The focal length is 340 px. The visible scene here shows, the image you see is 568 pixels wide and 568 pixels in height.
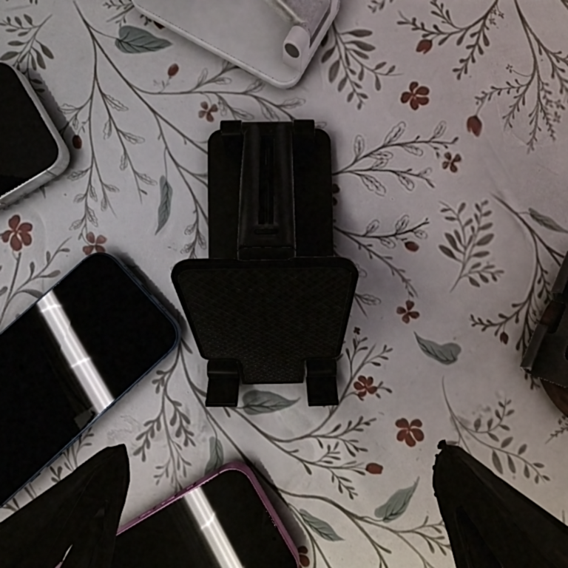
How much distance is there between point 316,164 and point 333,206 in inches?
1.02

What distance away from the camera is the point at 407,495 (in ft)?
0.63

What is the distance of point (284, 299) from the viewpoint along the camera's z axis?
0.13 meters

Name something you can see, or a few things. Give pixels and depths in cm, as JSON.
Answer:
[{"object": "black folding phone stand", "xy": [262, 174], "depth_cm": 16.3}, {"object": "blue phone", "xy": [55, 348], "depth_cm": 18.6}]

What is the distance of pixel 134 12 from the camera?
8.03 inches

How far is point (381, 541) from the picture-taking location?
0.629 feet

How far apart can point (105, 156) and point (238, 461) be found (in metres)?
0.19

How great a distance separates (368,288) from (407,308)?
0.03 m

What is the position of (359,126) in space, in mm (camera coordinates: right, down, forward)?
(45, -94, 201)

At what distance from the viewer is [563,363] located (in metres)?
0.17

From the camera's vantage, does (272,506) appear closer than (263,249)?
No

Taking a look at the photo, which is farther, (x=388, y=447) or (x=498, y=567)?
(x=388, y=447)

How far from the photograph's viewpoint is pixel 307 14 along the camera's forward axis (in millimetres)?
175

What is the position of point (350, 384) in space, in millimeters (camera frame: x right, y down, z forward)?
(38, 59, 195)

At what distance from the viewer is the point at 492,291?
0.20 m

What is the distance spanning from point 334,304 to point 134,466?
0.507 ft

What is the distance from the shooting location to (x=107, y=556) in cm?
8.5

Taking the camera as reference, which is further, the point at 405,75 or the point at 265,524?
the point at 405,75
